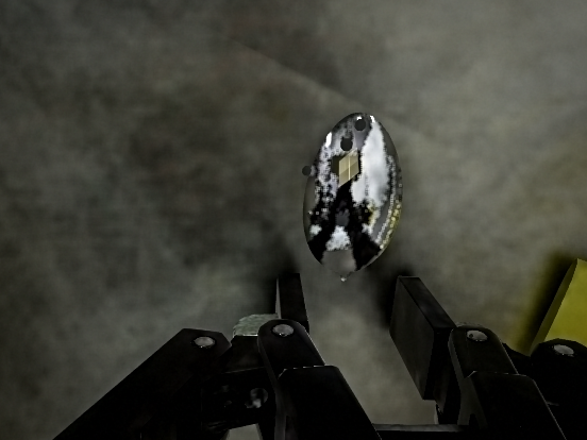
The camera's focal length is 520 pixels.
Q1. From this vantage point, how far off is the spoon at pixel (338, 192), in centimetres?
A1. approximately 15.3 cm

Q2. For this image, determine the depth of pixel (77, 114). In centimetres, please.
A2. approximately 13.8 cm

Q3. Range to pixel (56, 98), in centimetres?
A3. approximately 13.6 cm

